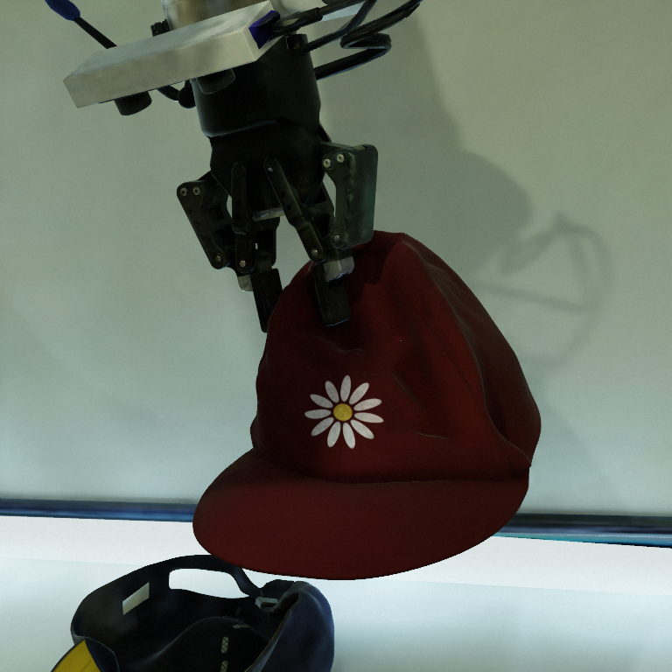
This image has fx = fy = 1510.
Prompt: Depth of the spot at pixel column 59, row 176 from the viewer in metres?
Response: around 1.301 metres

Prompt: From this vantage point, how far off is the maroon cap seen at column 414, row 419 in metres?
Response: around 0.870 metres

Prompt: The spot at pixel column 208, row 394: more than 0.9 metres from the lens or not? True or false?
Response: true

Prompt: Taking the spot at pixel column 662, row 162 as the reference, how far behind it is the spot at pixel column 194, row 579 in depth in metres?
Response: around 0.212 metres

Prompt: how far away is the spot at pixel column 296, row 152 from the camera in this shot
(in metres)
Response: around 0.893 metres

Prompt: Depth estimate for the spot at pixel column 619, row 195, please. (in metres)
Response: around 1.112 metres

